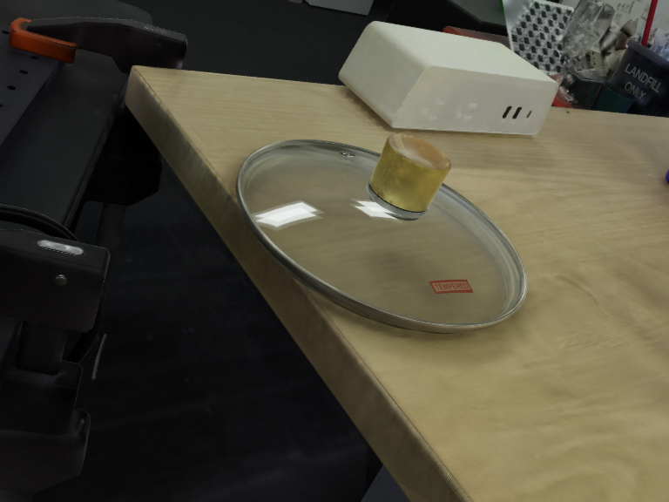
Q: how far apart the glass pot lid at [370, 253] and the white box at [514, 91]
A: 30.8 centimeters
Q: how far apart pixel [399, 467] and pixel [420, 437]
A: 1.9 centimeters
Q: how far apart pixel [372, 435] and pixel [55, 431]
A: 13.9 centimeters
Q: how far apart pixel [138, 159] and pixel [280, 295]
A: 22.6 centimeters
